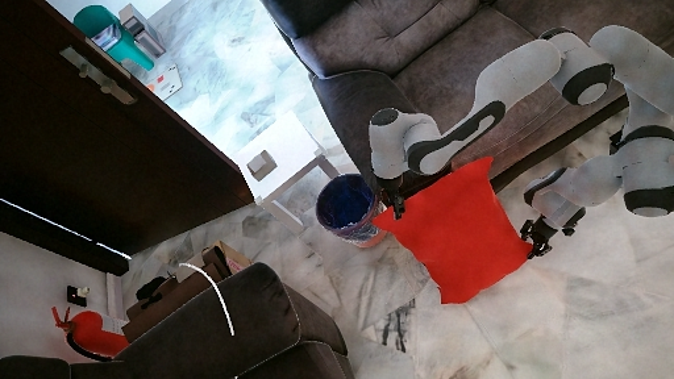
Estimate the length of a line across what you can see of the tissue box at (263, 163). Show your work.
Real span ≈ 11.5 cm
Endpoints: (251, 174), (272, 156)
Apparent span = √((272 - 251)² + (174 - 156)²) = 28 px
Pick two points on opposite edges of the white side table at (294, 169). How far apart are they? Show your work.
Real span ≈ 36.7 cm
Endpoints: (255, 203), (322, 147)
Apparent span = √((322 - 255)² + (203 - 147)²) = 87 px
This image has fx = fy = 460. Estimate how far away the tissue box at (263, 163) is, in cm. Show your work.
Depth = focal length × real span / apparent span = 460 × 11.5 / 28 = 188.9 cm
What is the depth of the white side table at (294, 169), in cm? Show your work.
Depth = focal length × real span / apparent span = 460 × 36.7 / 87 = 194.0 cm
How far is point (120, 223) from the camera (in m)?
2.369
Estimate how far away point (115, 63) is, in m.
1.637
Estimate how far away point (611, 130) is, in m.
1.787
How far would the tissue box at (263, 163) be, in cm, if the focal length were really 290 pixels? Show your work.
Depth = focal length × real span / apparent span = 290 × 11.5 / 28 = 119.1 cm
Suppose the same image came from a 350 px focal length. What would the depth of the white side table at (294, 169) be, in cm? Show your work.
Depth = focal length × real span / apparent span = 350 × 36.7 / 87 = 147.6 cm
